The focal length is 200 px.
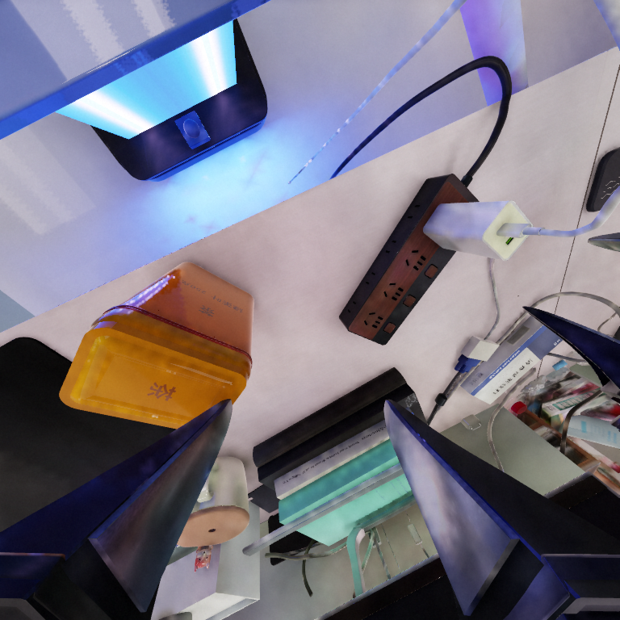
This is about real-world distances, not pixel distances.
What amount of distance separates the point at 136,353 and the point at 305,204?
188 millimetres

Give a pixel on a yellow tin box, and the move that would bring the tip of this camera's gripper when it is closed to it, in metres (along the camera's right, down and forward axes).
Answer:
(199,305), offset (-0.081, -0.055, 0.036)

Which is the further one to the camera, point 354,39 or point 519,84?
point 354,39

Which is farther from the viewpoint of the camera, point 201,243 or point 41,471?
point 41,471

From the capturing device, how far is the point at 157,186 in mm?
752

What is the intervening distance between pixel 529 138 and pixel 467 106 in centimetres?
101.6

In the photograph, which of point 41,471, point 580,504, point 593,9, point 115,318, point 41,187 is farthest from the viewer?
point 593,9

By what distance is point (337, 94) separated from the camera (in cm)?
75.3

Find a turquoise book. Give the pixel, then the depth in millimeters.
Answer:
[369, 466], 293 millimeters

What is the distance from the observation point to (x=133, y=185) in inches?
28.95

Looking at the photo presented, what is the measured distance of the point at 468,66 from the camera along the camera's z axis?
7.75 inches

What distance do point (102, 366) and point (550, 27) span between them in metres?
1.729

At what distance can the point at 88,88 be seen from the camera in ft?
0.503

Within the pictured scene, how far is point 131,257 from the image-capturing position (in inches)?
32.64

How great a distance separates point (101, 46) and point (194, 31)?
0.064 m

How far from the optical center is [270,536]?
0.299m

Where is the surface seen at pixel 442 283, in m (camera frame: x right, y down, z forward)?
(0.192, -0.038, 0.292)

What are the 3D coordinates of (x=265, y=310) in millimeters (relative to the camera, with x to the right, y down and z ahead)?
(-55, 1, 249)

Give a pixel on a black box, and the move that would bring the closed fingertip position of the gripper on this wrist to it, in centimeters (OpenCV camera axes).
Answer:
[388, 378], offset (13.0, 6.0, 21.6)

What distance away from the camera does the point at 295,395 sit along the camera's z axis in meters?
0.322

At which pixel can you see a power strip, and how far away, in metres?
[413,266], 0.240 metres
